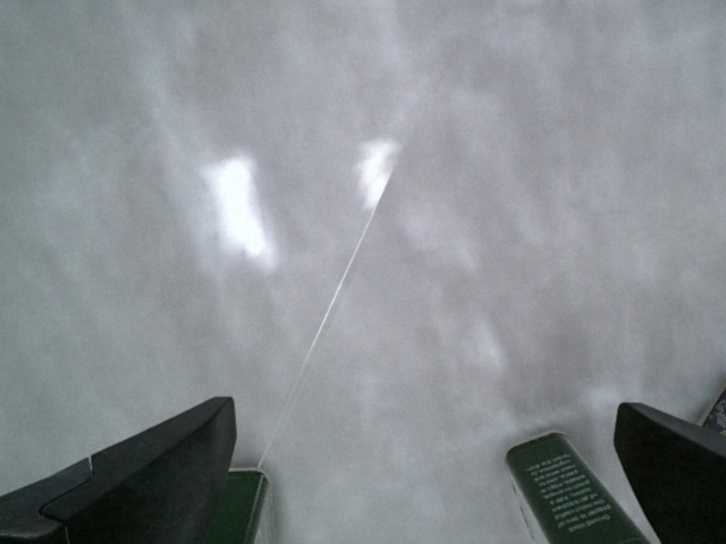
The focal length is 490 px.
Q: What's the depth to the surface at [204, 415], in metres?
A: About 0.092 metres.
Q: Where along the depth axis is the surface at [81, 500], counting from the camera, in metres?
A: About 0.060 metres.
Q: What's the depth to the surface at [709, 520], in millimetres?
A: About 77 millimetres.
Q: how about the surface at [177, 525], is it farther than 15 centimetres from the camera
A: No.
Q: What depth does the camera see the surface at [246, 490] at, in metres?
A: About 0.218 metres.
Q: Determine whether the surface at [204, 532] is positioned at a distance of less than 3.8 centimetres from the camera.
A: No.
